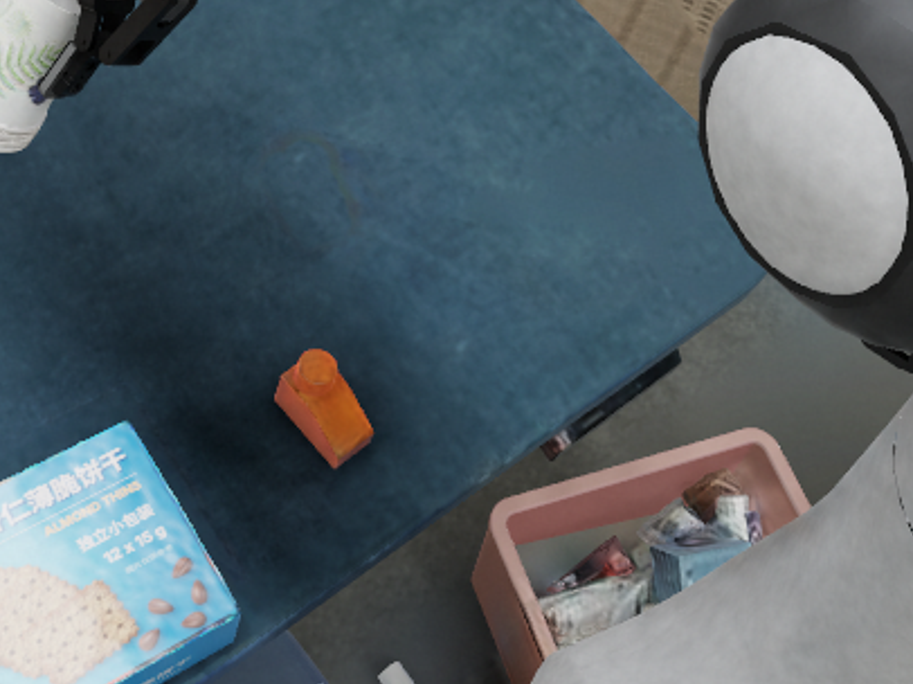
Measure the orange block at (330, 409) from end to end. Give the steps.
Actual span ~ 7.2 cm
Endpoints: (293, 366), (363, 447)
Span in pixels = sqrt((363 - 293)**2 + (447 - 366)**2) = 107 px
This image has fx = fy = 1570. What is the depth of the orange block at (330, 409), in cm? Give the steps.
Depth = focal length * actual span / span in pixels = 1570 * 7.2 / 107 = 105.6 cm
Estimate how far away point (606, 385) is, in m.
1.084
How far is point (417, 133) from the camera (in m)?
1.175
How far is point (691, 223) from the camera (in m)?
1.173
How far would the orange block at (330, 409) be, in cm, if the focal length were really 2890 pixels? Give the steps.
Depth = focal length * actual span / span in pixels = 2890 * 7.2 / 107 = 194.5 cm
